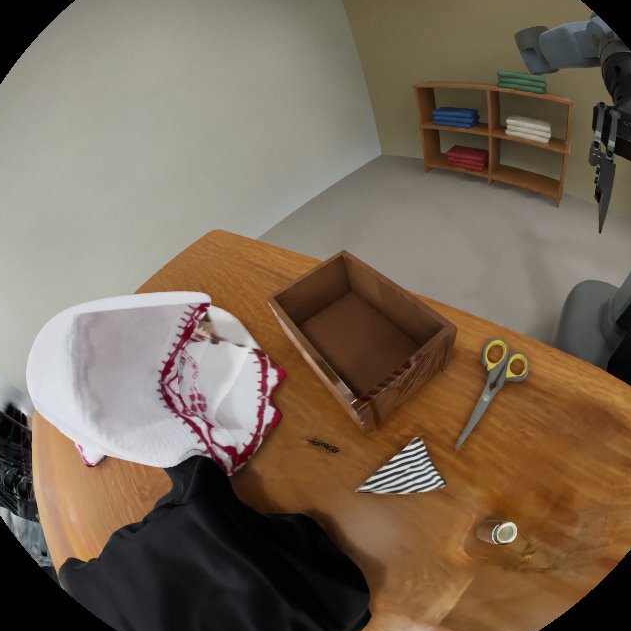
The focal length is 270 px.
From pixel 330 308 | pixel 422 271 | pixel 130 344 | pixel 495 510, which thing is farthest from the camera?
pixel 422 271

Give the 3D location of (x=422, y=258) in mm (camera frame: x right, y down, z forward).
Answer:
(630, -333, 1482)

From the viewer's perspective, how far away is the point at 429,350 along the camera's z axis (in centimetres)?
24.2

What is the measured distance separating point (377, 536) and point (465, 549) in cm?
9.2

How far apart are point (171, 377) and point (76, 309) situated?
0.281m

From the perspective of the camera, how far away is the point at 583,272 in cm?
101.3

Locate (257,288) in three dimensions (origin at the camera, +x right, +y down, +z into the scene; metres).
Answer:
(-0.112, -0.051, 0.511)

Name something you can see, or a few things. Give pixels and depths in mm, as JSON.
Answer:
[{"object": "wooden box", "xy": [391, 340], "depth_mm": 347}, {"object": "white cloth", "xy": [212, 375], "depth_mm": 391}, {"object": "small brownish cylinder", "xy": [493, 531], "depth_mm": 137}, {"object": "striped fabric triangle", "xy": [395, 474], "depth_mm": 242}]

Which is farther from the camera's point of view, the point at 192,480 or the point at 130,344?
the point at 130,344

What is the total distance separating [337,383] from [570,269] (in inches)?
67.25

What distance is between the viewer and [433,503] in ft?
0.691

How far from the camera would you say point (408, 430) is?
0.891 feet

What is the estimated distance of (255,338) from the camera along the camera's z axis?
42.7 centimetres

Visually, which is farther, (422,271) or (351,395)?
(422,271)

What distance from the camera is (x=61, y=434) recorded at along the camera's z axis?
0.414 m

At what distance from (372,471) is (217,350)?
29.9 centimetres

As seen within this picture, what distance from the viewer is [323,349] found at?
1.210ft

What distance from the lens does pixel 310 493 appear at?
0.256 meters
